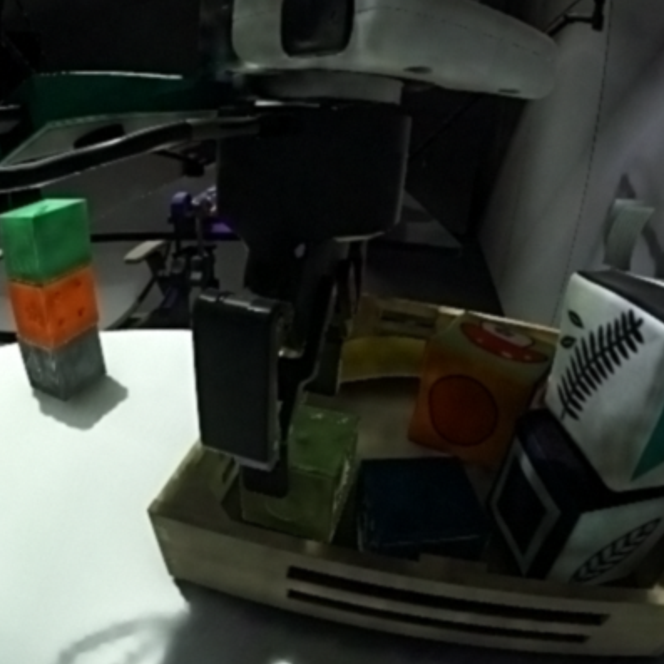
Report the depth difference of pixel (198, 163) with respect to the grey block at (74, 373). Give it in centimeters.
82.0

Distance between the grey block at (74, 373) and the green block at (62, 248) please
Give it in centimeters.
11.0

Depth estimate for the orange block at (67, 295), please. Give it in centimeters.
32.6

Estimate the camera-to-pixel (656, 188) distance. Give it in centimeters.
88.7

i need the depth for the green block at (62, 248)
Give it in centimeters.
30.8

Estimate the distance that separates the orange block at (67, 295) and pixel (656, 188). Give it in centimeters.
117.5

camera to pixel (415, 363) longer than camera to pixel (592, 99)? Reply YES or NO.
NO

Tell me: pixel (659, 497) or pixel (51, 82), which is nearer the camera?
pixel (51, 82)

